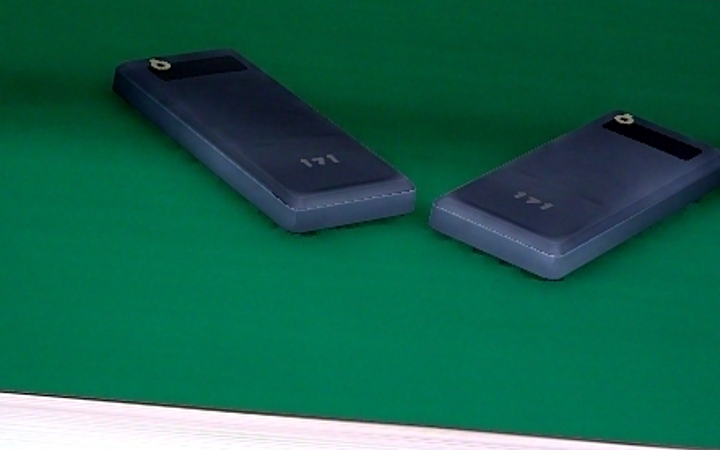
Nearer to camera: the spot at (595, 442), or the dark blue-grey slab near (571, 192)? -> the spot at (595, 442)
Nearer to camera: the spot at (582, 322), or the spot at (639, 2)? -> the spot at (582, 322)
please estimate depth for the spot at (478, 322) -> 76.5 centimetres
